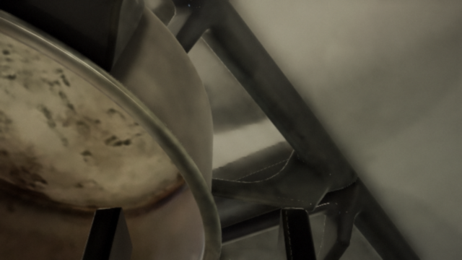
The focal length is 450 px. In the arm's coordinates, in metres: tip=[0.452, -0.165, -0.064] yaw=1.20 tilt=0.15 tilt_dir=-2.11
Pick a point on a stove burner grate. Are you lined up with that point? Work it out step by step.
Stove burner grate: at (238, 45)
Going straight down, the gripper lands at: (208, 198)
Offset right in the picture ≈ 0.001 m
Offset up in the picture ≈ 0.017 m
Picture right, in the arm's axes = (cos(yaw), sin(yaw)) = (cos(1.20), sin(1.20)) = (0.362, 0.932)
Picture up, in the arm's axes = (-sin(yaw), cos(yaw)) = (-0.932, 0.362)
Move = offset right · picture right + offset up · picture up = 0.001 · (0.362, 0.932) + 0.017 · (-0.932, 0.362) = (-0.015, 0.007) m
Goal = tip + move = (0.452, -0.165) + (-0.015, 0.007) = (0.437, -0.158) m
Length of the move = √((-0.015)² + 0.007²) = 0.017 m
Lined up (within 0.02 m)? 0.017 < 0.02, so yes
